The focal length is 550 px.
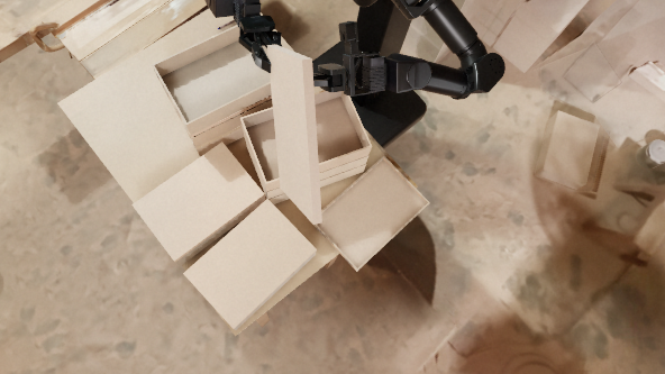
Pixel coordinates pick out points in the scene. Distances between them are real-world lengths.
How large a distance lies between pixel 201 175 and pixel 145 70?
509mm

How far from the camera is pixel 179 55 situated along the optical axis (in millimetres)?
1731

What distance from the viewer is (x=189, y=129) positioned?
5.549 ft

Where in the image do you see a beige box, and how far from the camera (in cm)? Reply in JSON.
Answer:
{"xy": [328, 173], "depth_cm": 181.6}

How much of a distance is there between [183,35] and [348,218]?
3.045ft

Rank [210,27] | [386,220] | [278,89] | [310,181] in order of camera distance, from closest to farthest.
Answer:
[310,181] → [278,89] → [386,220] → [210,27]

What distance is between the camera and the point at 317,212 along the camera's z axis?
3.893ft

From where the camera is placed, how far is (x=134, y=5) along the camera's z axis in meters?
2.097

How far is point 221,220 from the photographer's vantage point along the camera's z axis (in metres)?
1.765

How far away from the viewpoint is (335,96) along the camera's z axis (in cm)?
183.7

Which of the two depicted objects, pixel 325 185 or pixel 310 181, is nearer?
pixel 310 181

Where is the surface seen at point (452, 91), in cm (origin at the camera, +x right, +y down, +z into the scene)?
(31.9, -25.4, 146.9)

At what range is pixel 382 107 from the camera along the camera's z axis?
273.8 centimetres

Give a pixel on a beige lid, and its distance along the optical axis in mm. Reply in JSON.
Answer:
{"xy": [298, 70], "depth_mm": 1088}

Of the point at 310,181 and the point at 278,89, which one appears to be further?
the point at 278,89

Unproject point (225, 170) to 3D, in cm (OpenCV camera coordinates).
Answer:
(-35.4, -5.6, 181.5)

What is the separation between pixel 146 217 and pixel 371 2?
0.988 meters

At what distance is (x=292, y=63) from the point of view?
43.78 inches

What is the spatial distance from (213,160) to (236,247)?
1.002ft
